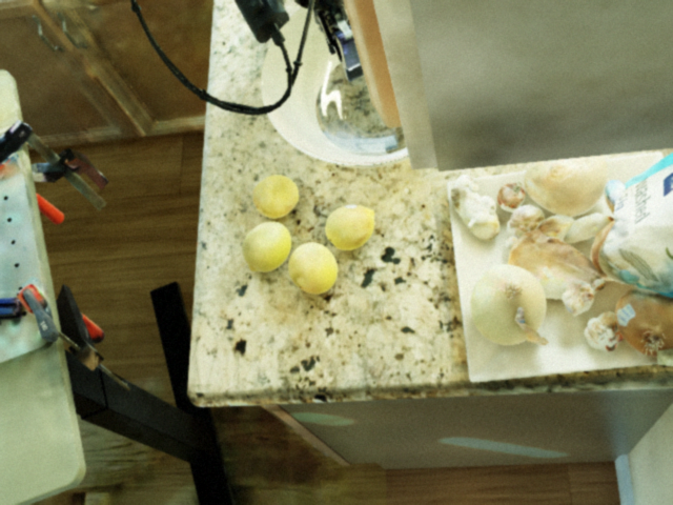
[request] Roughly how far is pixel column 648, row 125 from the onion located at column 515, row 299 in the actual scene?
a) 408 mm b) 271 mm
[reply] a
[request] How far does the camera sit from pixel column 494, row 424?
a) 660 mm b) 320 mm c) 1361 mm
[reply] c
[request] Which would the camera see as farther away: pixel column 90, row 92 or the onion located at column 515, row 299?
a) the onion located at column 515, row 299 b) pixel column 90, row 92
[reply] b
